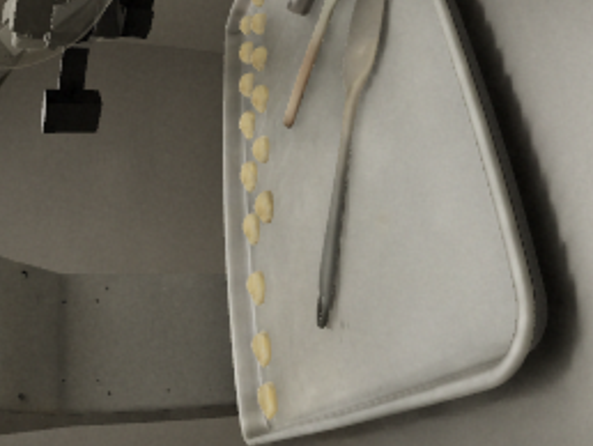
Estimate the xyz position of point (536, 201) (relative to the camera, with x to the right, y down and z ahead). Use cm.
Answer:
(10.2, -1.2, 20.2)

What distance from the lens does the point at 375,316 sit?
0.32 metres

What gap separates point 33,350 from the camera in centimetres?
55.2

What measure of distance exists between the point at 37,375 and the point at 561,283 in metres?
0.57

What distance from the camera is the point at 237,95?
2.408ft

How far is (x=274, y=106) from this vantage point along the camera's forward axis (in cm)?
57.8

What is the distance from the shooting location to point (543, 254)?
0.641 feet

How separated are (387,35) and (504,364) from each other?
0.824ft

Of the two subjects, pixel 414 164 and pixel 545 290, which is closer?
pixel 545 290

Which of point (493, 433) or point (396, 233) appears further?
point (396, 233)

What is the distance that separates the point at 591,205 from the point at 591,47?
0.07 metres

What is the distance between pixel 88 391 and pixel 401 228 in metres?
0.47

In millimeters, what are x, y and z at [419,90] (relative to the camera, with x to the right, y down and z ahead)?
(71, -81, 296)

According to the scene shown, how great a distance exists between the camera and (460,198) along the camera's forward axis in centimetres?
25.0

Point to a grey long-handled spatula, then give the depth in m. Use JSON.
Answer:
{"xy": [366, 51], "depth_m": 0.352}

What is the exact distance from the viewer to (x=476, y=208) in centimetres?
23.7

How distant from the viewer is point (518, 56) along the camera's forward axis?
0.22 m

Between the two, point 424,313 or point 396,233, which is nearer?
point 424,313
